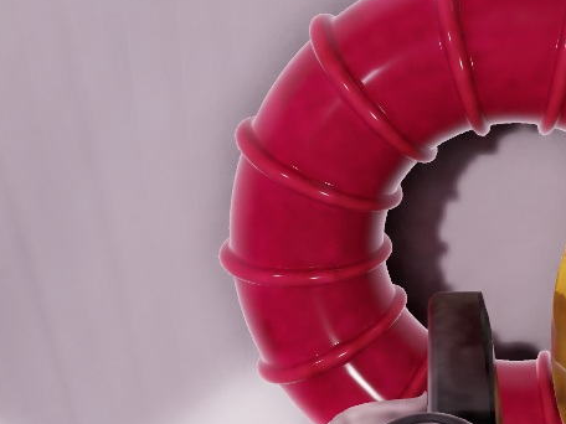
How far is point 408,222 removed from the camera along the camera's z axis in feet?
0.717

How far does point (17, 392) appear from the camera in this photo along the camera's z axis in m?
0.245

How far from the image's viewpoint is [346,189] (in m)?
0.193

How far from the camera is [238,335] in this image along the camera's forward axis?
23.2cm

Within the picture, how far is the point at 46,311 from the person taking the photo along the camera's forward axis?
0.238m

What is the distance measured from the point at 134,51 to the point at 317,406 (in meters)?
0.067

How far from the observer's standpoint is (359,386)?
202mm

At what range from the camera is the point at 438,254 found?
220 millimetres

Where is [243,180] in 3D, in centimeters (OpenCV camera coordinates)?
(-0.6, -0.5, 20.0)

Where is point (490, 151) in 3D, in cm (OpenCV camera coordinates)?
(3.5, -1.0, 21.2)

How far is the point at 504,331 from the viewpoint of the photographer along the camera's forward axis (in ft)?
0.729

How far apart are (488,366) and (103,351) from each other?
0.371 feet

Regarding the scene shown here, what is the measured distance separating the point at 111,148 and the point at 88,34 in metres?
0.020
